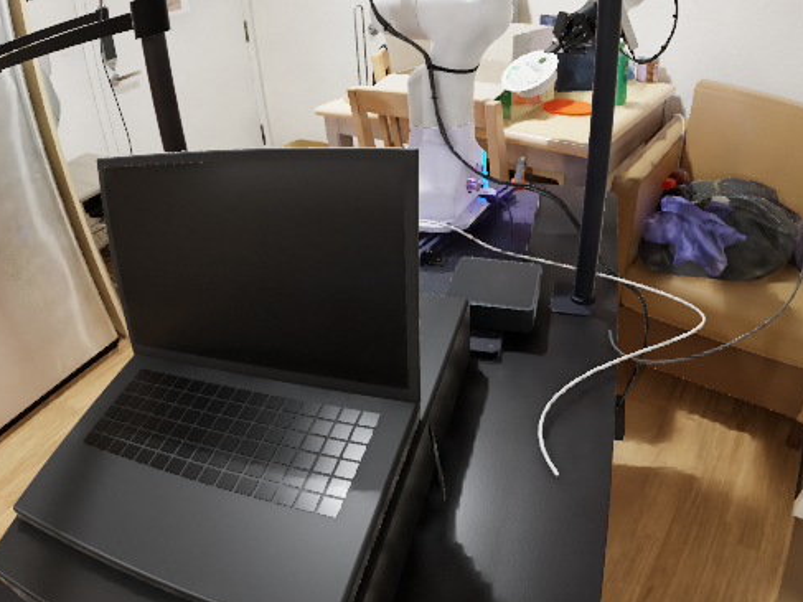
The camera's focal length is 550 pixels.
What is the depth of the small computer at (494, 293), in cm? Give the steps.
True span ≈ 12.0 cm
Endpoints: (446, 288), (537, 298)
Apparent span = √((537 − 446)² + (298 − 288)²) = 92 px
Distance from the camera = focal length × true span / apparent span = 550 × 12.0 / 92 = 71.7 cm
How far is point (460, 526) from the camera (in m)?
0.497
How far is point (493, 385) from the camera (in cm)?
65.1
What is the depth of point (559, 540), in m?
0.482
